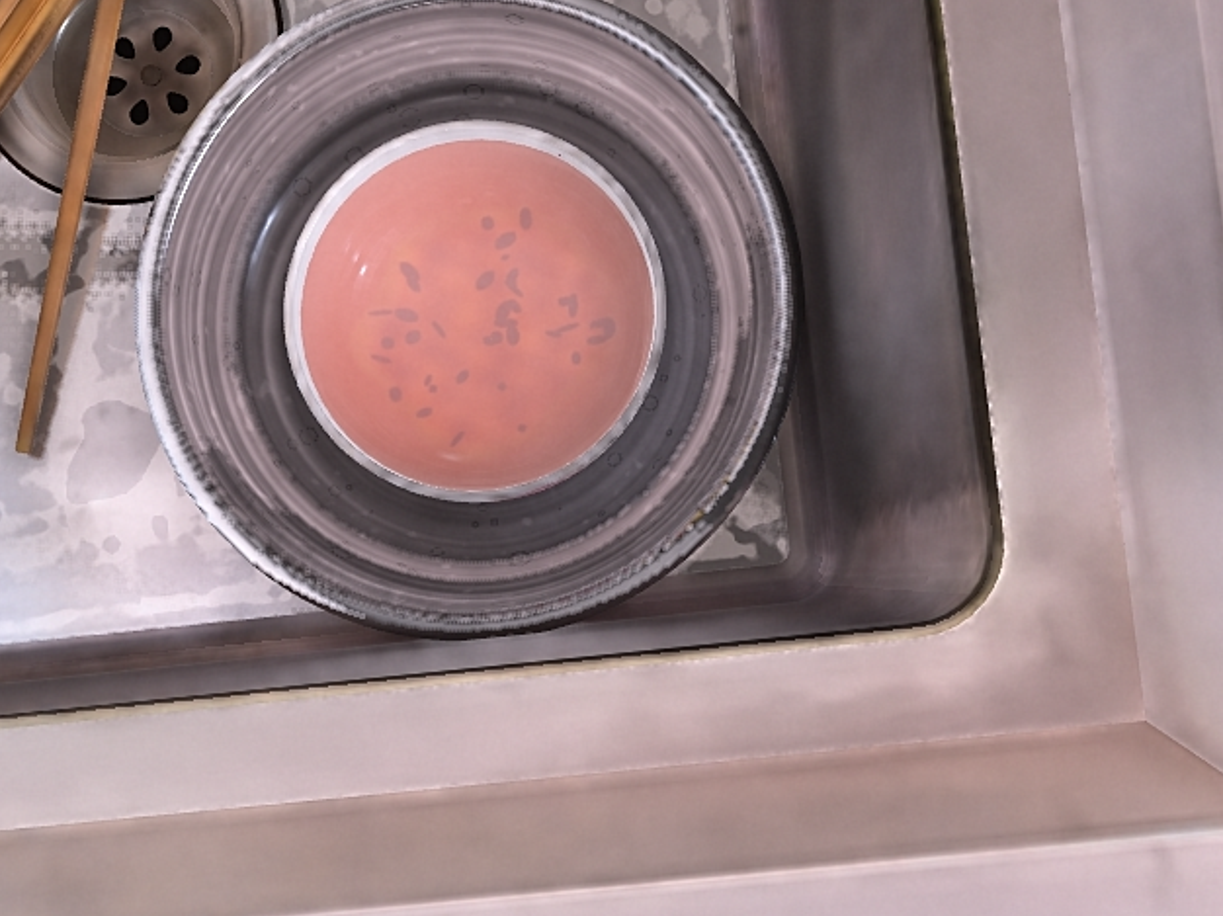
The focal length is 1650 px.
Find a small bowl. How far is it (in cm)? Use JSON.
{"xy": [549, 295], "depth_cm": 54.9}
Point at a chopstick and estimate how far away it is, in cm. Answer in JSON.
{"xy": [8, 83], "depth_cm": 57.3}
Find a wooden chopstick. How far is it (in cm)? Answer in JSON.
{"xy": [16, 20], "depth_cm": 57.4}
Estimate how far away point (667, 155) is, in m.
0.54
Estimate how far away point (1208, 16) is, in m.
0.32
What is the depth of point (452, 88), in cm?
55.6
